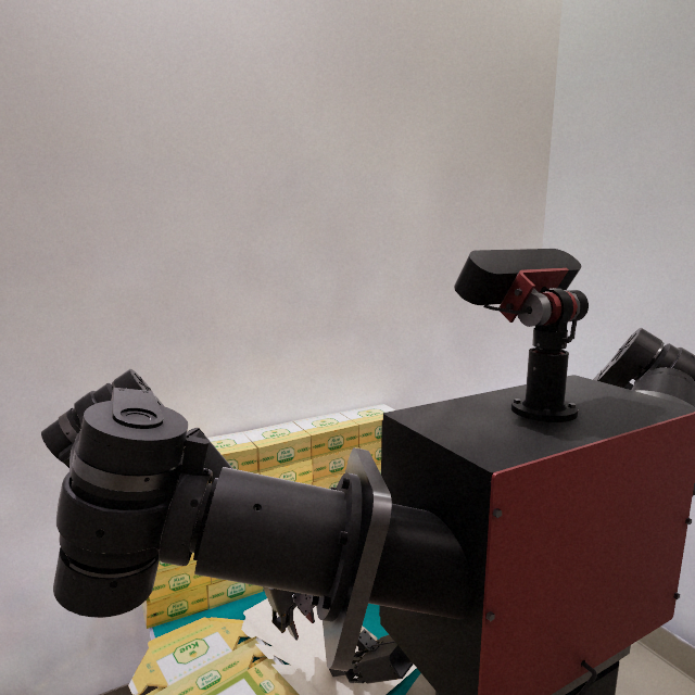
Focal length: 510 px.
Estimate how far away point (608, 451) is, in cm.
48.4
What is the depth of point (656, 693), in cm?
143.6
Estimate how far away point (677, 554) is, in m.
0.591
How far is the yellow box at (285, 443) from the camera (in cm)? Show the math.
True span ≈ 14.8 cm
Endpoints: (256, 451), (310, 437)
Apparent span = sqrt((310 - 256)^2 + (451 - 437)^2) = 56 px
Distance = focal length * true span / apparent span = 510 * 14.8 / 56 = 134.8 cm
